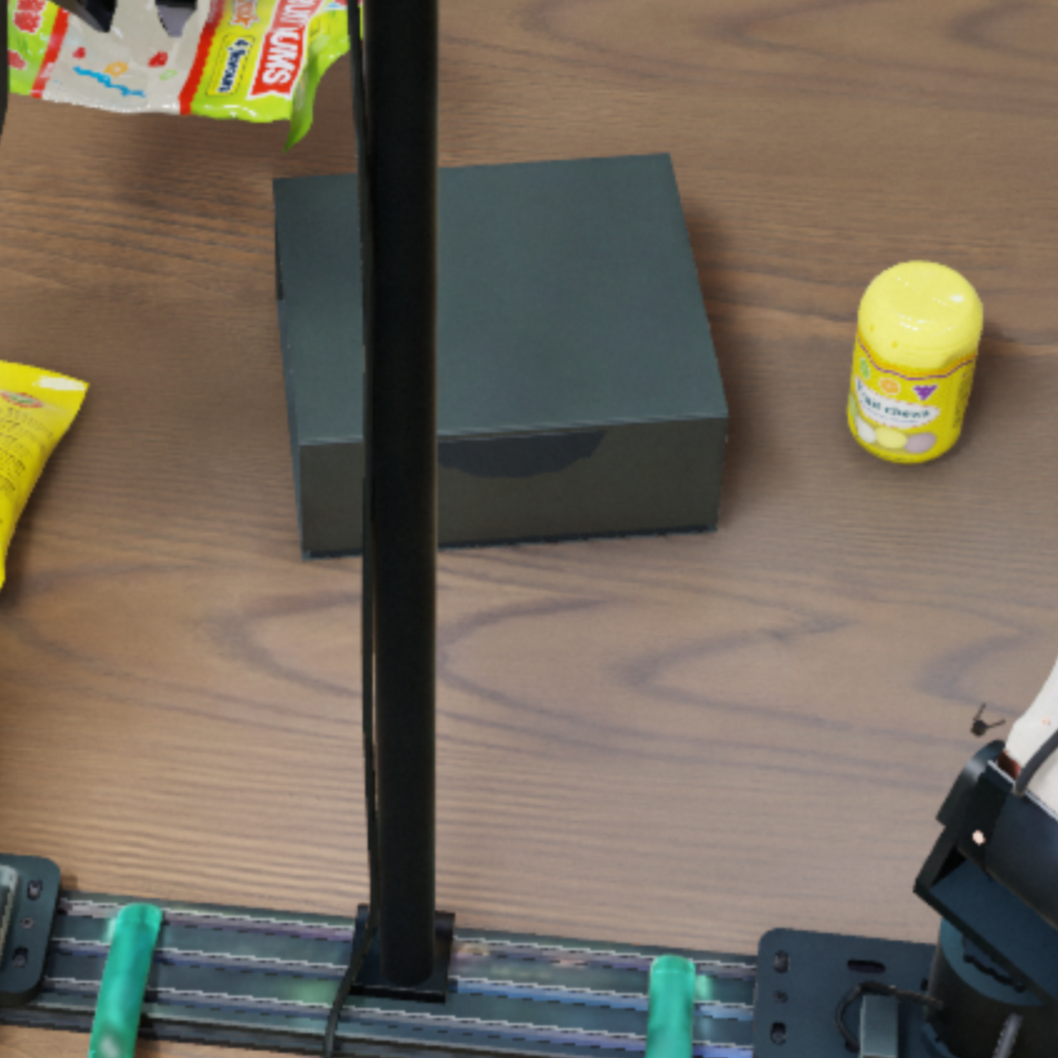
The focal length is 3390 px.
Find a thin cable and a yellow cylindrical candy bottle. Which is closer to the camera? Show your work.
Thin cable: at (353, 11), depth ≈ 102.0 cm
Yellow cylindrical candy bottle: at (929, 353), depth ≈ 160.2 cm
Compare the depths: 102.0 < 160.2
Answer: thin cable
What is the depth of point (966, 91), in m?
1.861
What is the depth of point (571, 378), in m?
1.596
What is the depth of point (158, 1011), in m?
1.428
